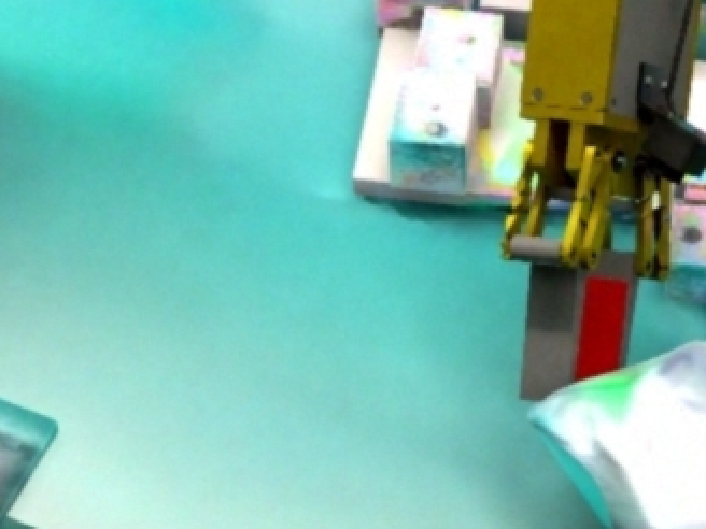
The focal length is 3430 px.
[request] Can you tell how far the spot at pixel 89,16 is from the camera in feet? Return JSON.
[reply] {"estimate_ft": 5.6}
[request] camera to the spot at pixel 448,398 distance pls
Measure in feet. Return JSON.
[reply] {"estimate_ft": 5.2}
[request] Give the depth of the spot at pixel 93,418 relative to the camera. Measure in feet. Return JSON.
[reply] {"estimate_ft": 5.2}
